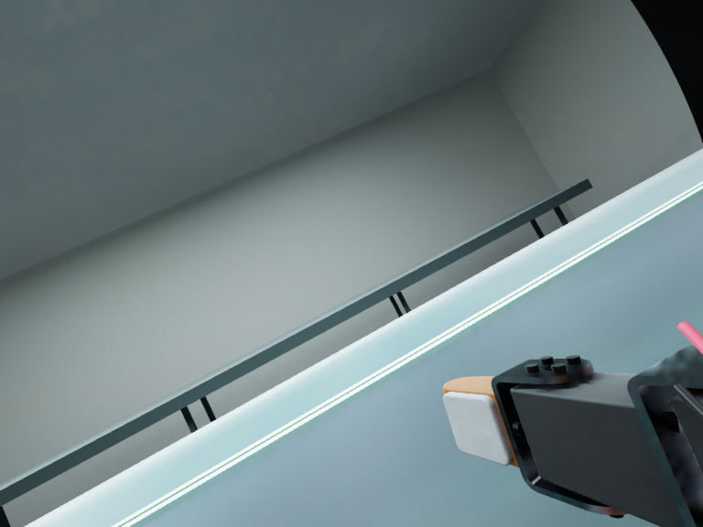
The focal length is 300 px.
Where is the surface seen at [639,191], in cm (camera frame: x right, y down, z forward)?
(80.2, -20.0, 84.6)

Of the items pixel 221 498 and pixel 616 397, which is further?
pixel 221 498

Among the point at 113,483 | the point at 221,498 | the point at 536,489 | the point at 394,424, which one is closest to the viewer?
the point at 536,489

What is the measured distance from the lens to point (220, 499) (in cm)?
33.6

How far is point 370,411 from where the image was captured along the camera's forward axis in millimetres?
360

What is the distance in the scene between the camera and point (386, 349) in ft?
1.88

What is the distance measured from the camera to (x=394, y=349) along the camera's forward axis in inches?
21.66

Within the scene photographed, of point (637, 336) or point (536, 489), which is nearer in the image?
point (536, 489)

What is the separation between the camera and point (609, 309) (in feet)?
1.01

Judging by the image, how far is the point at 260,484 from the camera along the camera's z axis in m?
0.32

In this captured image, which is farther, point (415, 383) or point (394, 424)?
point (415, 383)

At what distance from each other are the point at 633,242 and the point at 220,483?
67.7 cm

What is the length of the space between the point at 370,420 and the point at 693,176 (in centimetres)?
91.5

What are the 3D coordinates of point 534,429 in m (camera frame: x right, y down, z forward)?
(0.057, 0.052, 0.094)

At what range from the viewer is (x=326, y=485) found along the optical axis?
10.28 inches

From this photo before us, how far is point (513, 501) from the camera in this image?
162 mm

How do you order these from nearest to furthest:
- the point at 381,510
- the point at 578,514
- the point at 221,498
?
the point at 578,514
the point at 381,510
the point at 221,498

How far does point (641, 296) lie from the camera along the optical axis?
0.30 metres

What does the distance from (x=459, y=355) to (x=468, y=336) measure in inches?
2.41

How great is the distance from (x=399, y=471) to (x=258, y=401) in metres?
0.56

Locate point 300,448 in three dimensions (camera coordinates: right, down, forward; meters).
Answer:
(-0.060, 0.218, 0.357)

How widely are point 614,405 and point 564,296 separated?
0.39m

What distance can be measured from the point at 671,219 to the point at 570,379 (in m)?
0.61
